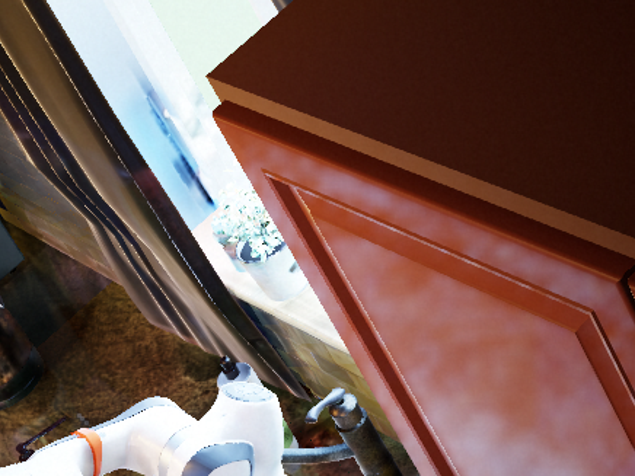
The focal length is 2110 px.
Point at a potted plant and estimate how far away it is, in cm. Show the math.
Location: (286, 283)
Endpoints: (222, 189), (294, 297)
Size in pixels = √((294 - 222)² + (297 - 189)²) = 130 px
Real size ≈ 20.1 cm
Distance from the camera = focal length · real size / size in pixels = 2110 · 20.1 / 130 = 326.2 cm
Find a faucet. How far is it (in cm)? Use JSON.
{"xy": [363, 449], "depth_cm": 303.1}
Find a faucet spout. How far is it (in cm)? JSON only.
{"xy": [345, 450], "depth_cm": 304.1}
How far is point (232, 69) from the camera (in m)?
1.719
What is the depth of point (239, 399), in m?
2.684
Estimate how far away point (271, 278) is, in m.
3.170
